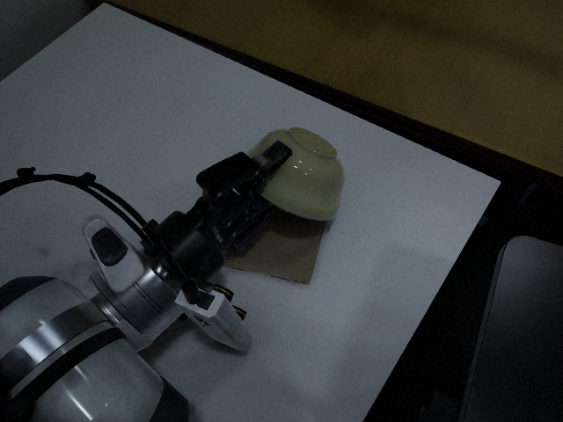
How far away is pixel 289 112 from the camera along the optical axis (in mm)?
651

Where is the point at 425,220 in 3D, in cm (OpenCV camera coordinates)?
(17.5, 1.1, 54.3)

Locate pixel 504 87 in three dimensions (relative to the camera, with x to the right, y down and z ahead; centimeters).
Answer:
(31.7, -17.6, 63.2)

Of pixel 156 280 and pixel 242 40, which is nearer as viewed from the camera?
pixel 156 280

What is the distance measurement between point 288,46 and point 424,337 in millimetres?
835

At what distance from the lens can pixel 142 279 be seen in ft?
1.296

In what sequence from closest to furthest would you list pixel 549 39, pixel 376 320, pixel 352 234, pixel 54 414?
pixel 54 414
pixel 376 320
pixel 352 234
pixel 549 39

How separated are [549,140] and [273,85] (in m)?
0.389

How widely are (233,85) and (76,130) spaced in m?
0.247

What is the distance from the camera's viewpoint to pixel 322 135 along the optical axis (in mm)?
624

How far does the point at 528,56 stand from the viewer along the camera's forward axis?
0.657 meters

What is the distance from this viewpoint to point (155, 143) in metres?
0.645

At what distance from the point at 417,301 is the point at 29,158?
573 millimetres

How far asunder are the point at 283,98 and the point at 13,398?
513 mm

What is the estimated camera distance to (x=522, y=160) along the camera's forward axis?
22.43 inches

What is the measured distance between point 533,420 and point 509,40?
57.5 cm

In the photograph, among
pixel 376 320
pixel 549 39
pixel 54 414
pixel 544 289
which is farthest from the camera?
pixel 549 39

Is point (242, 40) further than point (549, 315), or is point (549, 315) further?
point (242, 40)

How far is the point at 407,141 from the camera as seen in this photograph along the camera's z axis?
23.79 inches

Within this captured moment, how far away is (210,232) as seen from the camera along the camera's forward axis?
441 mm

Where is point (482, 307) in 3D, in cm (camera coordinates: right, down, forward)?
(54.0, 25.9, 119.5)

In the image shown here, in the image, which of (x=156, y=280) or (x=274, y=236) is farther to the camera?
(x=274, y=236)

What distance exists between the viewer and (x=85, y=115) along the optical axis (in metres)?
0.688
